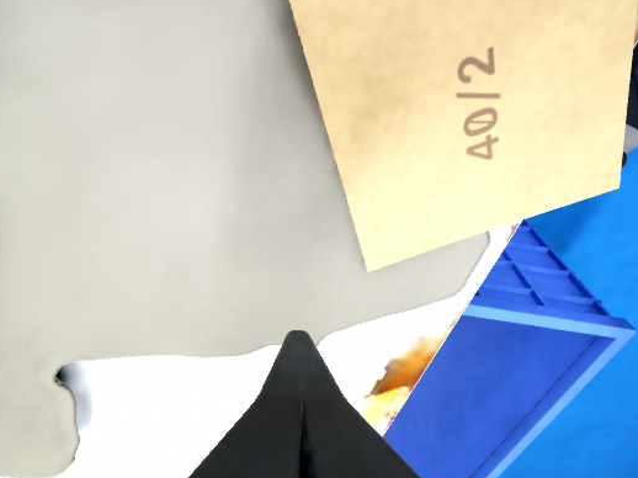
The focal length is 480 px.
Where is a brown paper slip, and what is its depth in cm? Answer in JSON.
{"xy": [495, 3], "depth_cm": 13.3}
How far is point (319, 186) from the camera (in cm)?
16.3
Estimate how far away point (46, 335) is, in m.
0.185
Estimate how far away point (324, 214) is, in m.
0.170
